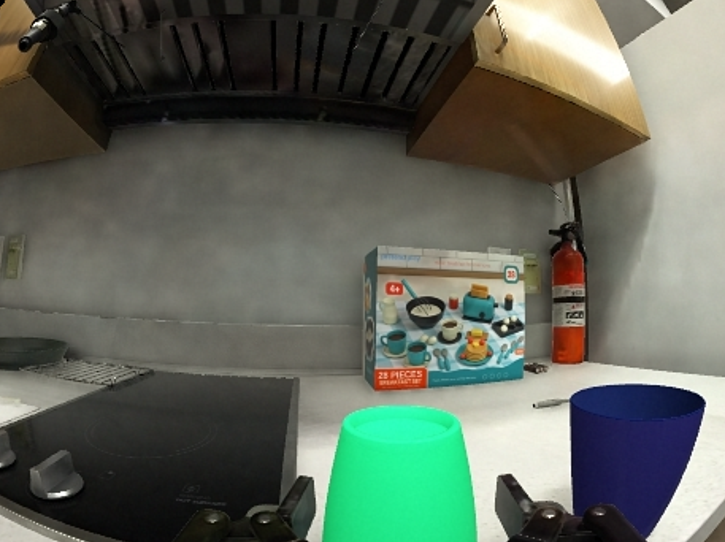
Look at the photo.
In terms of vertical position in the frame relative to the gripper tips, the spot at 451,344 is further up.
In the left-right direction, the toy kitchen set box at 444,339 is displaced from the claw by 3 in right.
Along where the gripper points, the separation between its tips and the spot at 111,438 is 2 in.
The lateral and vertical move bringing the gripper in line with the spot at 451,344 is 4 in right and 1 in up.
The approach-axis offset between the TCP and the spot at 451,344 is 16 in.
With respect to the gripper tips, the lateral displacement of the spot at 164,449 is 8 in left.
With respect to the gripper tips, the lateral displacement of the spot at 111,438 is 10 in left.
